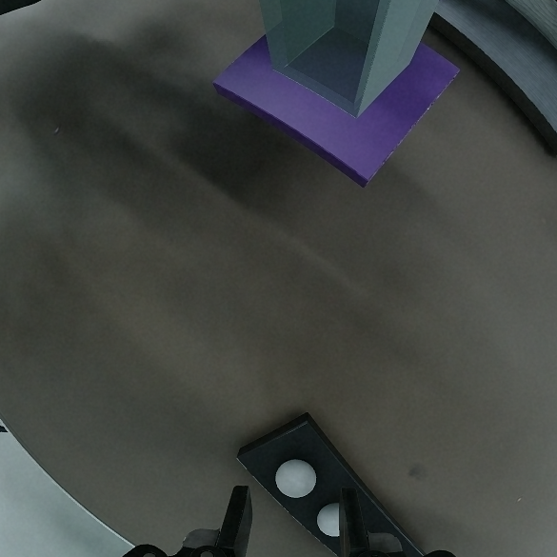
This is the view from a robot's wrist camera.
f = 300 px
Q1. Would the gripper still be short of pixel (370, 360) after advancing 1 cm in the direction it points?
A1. Yes.

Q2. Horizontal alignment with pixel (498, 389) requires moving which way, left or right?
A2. Confirmed: right.

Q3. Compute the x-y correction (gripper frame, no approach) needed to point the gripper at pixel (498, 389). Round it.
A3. Move 12 cm to the right and 3 cm up.

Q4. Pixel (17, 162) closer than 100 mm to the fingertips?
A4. No.

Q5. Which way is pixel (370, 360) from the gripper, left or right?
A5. I'm going with right.

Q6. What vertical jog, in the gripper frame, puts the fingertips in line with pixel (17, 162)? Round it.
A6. The TCP, moving up or down in the end effector's frame to center on pixel (17, 162), needs to go 19 cm up.

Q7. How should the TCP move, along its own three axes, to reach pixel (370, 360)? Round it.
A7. The TCP reaches pixel (370, 360) after a tool-frame translation of 4 cm to the right, 6 cm up and 3 cm forward.

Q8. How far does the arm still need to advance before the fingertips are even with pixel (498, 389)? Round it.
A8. 3 cm along the approach axis.

